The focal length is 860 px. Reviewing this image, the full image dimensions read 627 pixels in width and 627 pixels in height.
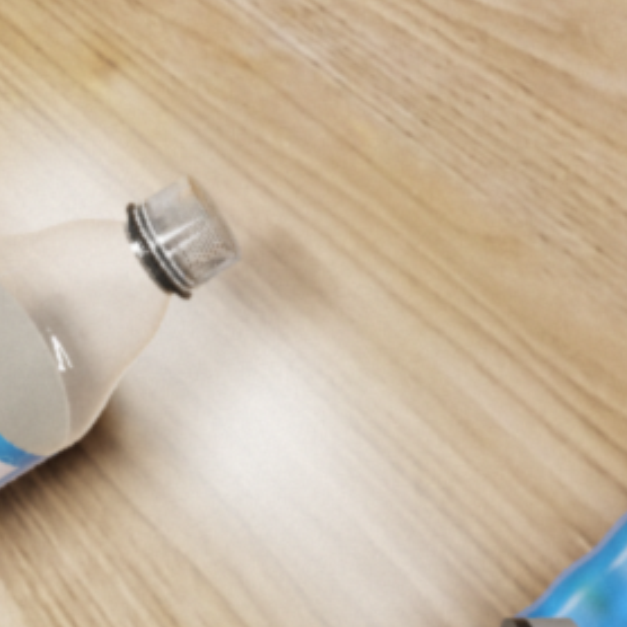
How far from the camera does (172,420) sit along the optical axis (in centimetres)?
27.9

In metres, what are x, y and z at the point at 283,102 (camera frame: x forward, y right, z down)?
(0.287, -0.011, -0.072)

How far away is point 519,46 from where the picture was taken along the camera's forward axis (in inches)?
10.76

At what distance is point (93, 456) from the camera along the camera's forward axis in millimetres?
283

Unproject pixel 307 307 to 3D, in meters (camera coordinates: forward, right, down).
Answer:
(0.275, -0.003, -0.002)

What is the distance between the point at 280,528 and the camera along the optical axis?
267 millimetres

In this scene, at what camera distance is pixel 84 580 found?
0.909 feet

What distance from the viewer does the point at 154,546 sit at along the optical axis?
10.78 inches

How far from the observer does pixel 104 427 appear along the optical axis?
0.28 metres

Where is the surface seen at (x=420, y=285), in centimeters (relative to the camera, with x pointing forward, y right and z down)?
(26.9, 3.2, -0.9)

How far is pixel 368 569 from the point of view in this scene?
0.26m

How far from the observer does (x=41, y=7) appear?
1.034 ft
